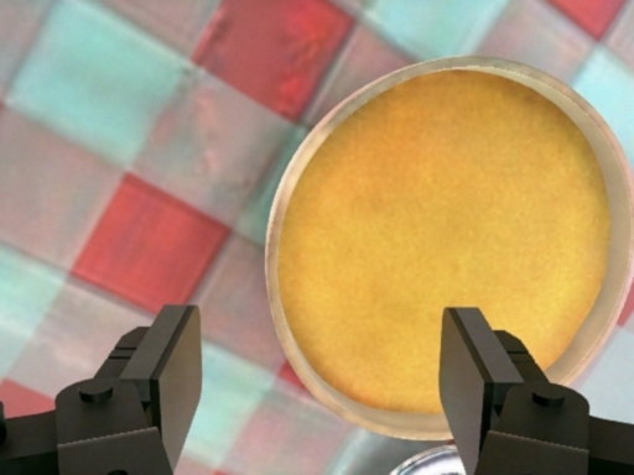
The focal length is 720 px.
I want to know how far the surface at x=467, y=363 is from the camera. I need it in cm. Tell me briefly.
Answer: Somewhere near 12.9 centimetres.
I want to know how far the surface at x=368, y=225 is from the camera. I need it in cm. Tell me briefly.
Answer: Somewhere near 21.1 centimetres.
I want to know how far the surface at x=390, y=275 is from the camera. I need it in cm. Tell me briefly.
Answer: Somewhere near 21.7 centimetres.
I want to know how far the surface at x=312, y=369 is from the camera. I need it in cm. Tell me briefly.
Answer: Somewhere near 21.8 centimetres.
I want to know how far the surface at x=384, y=212 is from the camera. I need it in cm. Tell me briefly.
Answer: Somewhere near 21.1 centimetres.
I want to know how far the surface at x=326, y=377 is from the camera. I need it in cm. Tell me briefly.
Answer: Somewhere near 22.0 centimetres.
